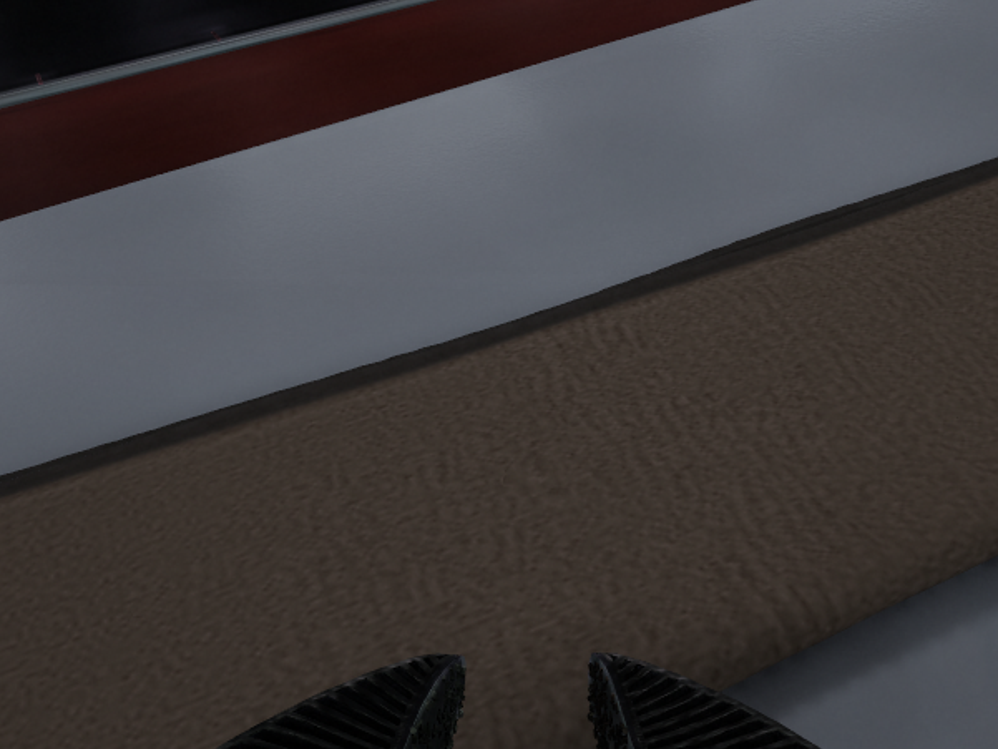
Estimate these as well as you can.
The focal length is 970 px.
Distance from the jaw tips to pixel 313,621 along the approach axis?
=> ~3.5 in
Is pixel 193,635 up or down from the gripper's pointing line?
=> Down
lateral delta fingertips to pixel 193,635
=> Left by 3.6 in
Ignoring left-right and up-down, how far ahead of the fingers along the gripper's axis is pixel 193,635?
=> ~3.4 in
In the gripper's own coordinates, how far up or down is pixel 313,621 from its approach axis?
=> Down by 1.3 in
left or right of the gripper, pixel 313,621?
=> Left
